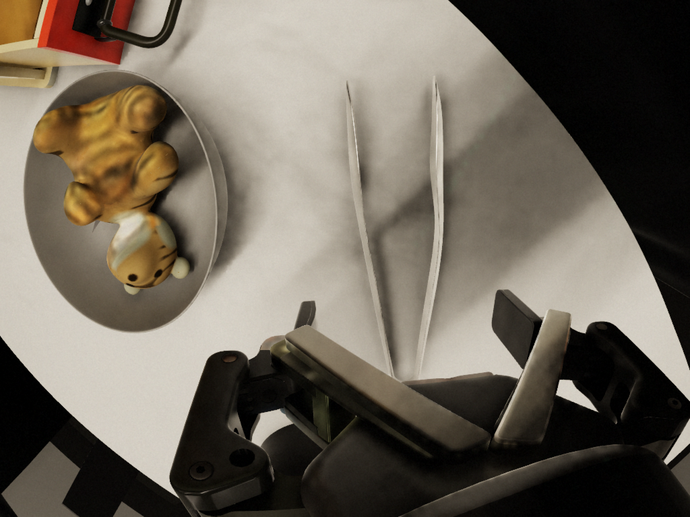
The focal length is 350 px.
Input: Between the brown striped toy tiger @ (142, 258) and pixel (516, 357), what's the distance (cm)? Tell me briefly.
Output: Estimated: 21.4 centimetres.
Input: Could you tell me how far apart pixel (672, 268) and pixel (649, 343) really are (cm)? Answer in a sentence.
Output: They're about 9.2 centimetres apart.
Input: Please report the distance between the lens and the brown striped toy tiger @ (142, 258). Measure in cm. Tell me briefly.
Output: 19.6 centimetres or so.
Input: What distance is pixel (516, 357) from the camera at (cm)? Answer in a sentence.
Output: Pixel (516, 357) sits about 13.7 centimetres away.
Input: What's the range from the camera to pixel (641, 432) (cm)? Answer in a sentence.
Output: I'd estimate 6.7 centimetres.
